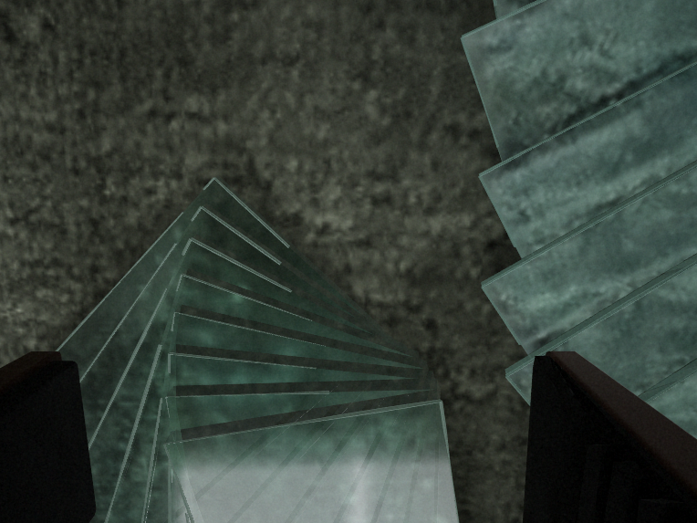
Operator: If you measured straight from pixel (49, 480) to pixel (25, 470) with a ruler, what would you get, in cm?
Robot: 0.6 centimetres
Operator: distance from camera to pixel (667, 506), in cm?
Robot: 3.8 centimetres
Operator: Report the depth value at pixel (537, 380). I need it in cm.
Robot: 6.5 centimetres
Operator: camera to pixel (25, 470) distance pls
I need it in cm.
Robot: 5.6 centimetres
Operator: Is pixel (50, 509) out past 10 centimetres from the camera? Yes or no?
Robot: no
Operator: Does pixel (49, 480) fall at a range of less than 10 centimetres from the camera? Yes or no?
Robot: yes
